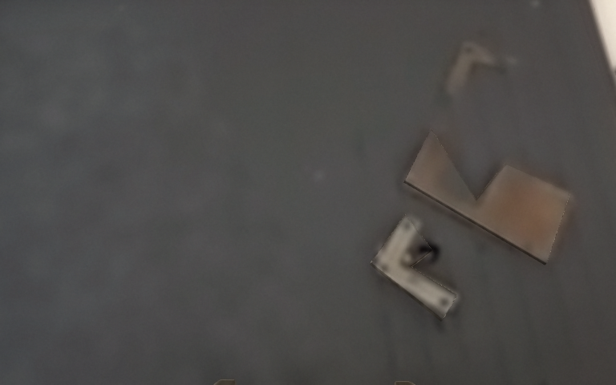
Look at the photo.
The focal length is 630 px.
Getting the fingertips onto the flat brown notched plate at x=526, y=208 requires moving 51 mm to the right, 10 mm up and 55 mm forward.
